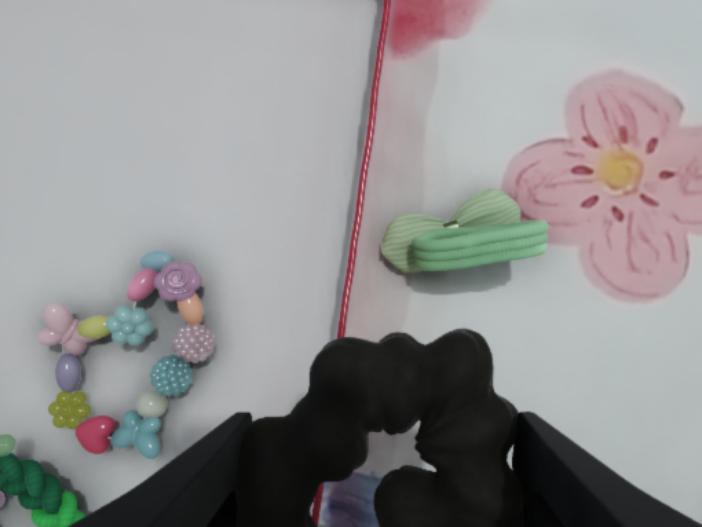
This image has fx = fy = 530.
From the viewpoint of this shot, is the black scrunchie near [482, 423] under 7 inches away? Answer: yes
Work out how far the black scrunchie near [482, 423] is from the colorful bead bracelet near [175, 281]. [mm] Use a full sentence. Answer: From the black scrunchie near [482, 423] to the colorful bead bracelet near [175, 281] it is 115 millimeters.
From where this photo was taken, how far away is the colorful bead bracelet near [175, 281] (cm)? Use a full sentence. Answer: The colorful bead bracelet near [175, 281] sits 17.6 centimeters from the camera.
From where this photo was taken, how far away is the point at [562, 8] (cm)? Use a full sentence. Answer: The point at [562, 8] lies at roughly 19.1 centimeters from the camera.
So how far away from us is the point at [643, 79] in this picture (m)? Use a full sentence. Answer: The distance from the camera to the point at [643, 79] is 0.185 meters.
